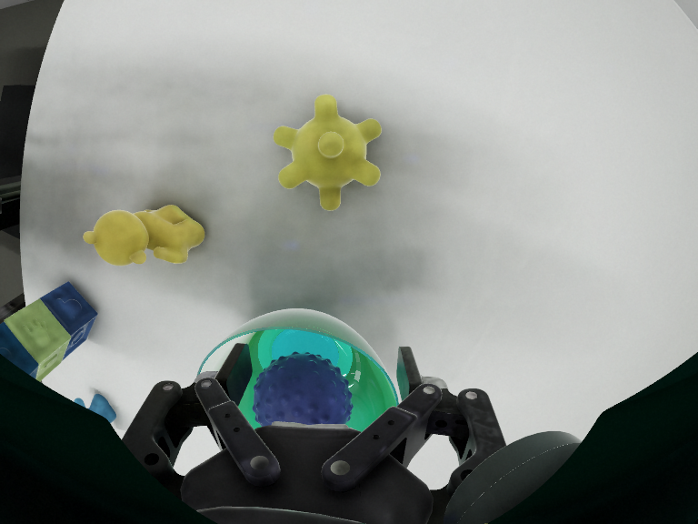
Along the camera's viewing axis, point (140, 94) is 21.5 cm out.
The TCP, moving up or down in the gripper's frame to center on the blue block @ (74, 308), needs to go 1.6 cm down.
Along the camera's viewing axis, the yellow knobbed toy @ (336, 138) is 16.8 cm out.
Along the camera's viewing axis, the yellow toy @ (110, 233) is 17.8 cm out.
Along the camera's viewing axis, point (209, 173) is 24.0 cm out.
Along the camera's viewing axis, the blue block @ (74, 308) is 25.0 cm out.
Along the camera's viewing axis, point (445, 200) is 25.1 cm out.
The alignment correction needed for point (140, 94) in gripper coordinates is 16.8 cm left and 18.3 cm up.
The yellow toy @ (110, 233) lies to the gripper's left.
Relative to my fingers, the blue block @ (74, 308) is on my left.
